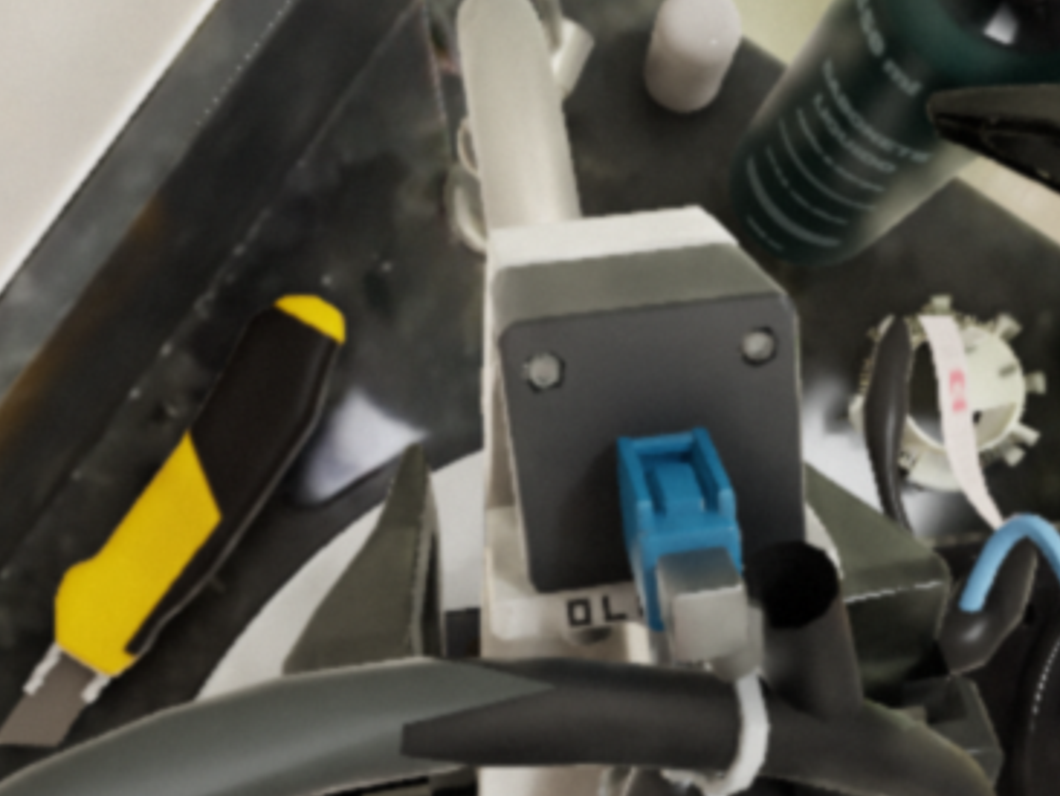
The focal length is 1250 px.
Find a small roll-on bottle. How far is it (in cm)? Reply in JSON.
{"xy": [684, 24], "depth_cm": 41.4}
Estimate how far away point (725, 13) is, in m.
0.416
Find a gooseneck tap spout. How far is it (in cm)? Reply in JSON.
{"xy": [496, 41], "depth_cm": 23.9}
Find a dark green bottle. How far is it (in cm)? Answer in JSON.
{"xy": [919, 7], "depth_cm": 26.8}
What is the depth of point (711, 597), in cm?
10.5
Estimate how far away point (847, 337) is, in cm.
46.6
